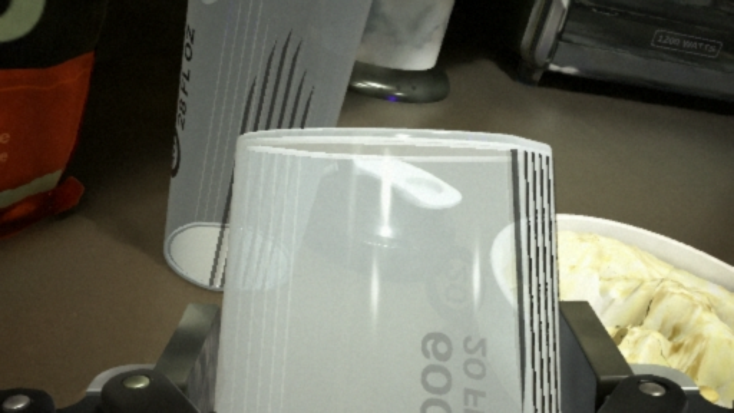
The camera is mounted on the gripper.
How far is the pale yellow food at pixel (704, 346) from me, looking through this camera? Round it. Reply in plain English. About 36 centimetres from the camera.
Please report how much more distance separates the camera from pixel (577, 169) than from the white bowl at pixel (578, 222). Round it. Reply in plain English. Depth difference is 27 centimetres.
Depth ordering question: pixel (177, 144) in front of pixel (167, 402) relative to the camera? Nope.
